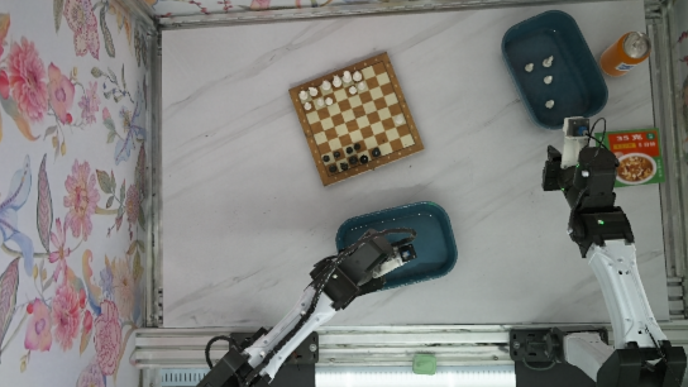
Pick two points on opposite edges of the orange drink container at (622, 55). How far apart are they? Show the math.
True size ~ 11.3 cm
Endpoints: (604, 71), (647, 36)
Size in the image = sqrt((647 - 604)**2 + (71 - 36)**2) = 55 px
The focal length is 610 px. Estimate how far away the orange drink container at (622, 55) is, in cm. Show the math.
Depth = focal length * true size / size in the image = 610 * 11.3 / 55 = 125.3 cm
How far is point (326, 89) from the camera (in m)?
1.380
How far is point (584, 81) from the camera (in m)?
1.333
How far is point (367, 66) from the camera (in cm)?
138.1
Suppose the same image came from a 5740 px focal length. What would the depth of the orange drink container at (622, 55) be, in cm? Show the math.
Depth = focal length * true size / size in the image = 5740 * 11.3 / 55 = 1179.3 cm
